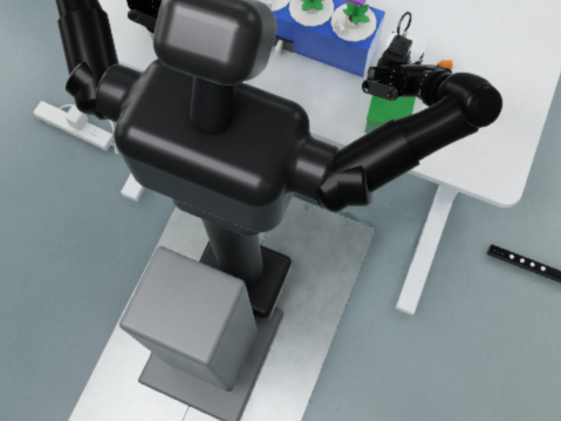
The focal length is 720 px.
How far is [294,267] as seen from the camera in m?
2.349

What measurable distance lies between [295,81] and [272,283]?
0.667 m

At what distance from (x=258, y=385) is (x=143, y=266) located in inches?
20.92

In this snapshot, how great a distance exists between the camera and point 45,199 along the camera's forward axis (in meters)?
2.456

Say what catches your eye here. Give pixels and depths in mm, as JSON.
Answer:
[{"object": "blue box", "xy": [356, 56], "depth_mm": 1678}, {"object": "green plant", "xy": [319, 5], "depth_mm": 1632}, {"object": "power strip", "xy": [79, 129], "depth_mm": 2479}, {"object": "black power bar", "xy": [503, 256], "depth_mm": 2331}]

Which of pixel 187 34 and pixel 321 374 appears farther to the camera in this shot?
pixel 321 374

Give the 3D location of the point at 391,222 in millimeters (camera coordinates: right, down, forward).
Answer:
(369, 37, 2413)

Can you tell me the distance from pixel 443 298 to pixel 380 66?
116.9cm

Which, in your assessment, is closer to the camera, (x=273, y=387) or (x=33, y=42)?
(x=273, y=387)

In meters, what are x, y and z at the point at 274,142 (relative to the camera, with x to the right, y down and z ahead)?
(-0.010, -0.111, 1.172)

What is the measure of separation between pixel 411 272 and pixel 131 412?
3.144ft

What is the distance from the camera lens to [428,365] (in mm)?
2267

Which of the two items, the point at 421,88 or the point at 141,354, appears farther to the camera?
the point at 141,354

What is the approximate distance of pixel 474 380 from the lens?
7.384 ft

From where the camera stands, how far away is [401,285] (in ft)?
7.697

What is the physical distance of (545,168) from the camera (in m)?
2.466

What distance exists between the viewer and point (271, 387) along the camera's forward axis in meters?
2.233

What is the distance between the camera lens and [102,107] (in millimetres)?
1242
